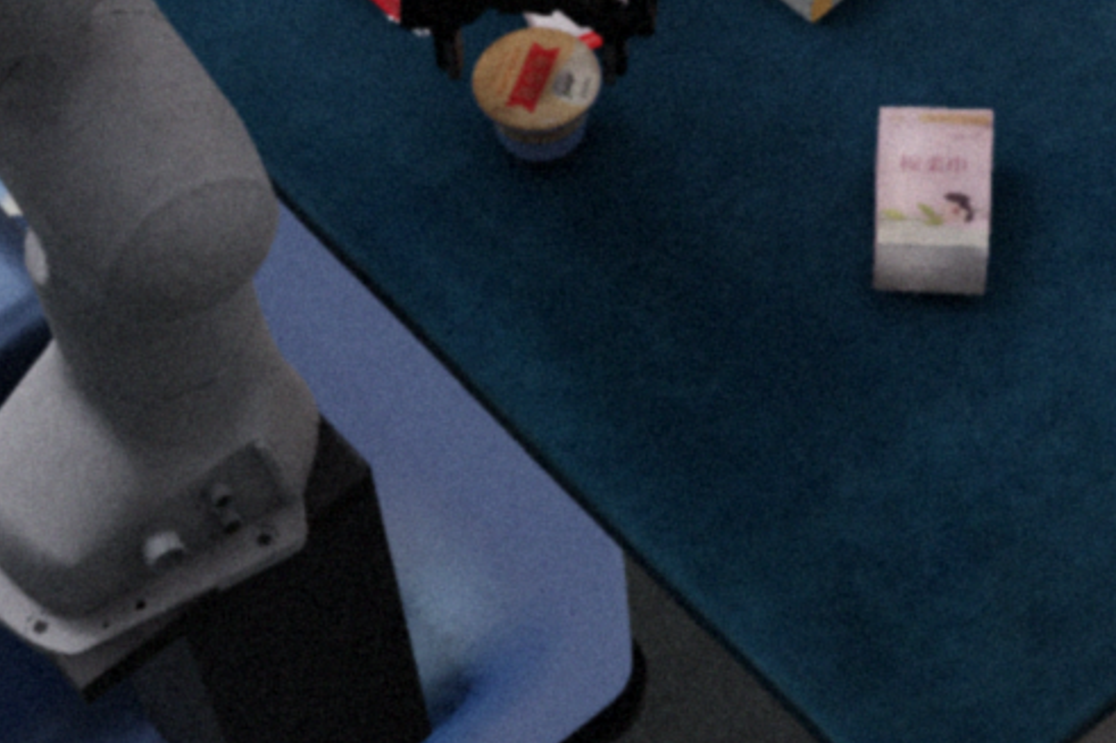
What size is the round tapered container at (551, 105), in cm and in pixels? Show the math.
Physical size: about 7.8 cm
Edge pixels: (505, 34), (577, 142)
Apparent size = sqrt((577 - 505)^2 + (142 - 34)^2) = 130 px
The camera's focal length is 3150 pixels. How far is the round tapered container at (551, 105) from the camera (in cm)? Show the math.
Depth = focal length * physical size / apparent size = 3150 * 7.8 / 130 = 189.0 cm
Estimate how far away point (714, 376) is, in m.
1.813
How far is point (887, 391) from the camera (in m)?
1.798
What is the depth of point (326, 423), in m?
1.822
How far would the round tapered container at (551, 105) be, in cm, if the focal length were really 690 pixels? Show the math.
Depth = focal length * physical size / apparent size = 690 * 7.8 / 130 = 41.4 cm
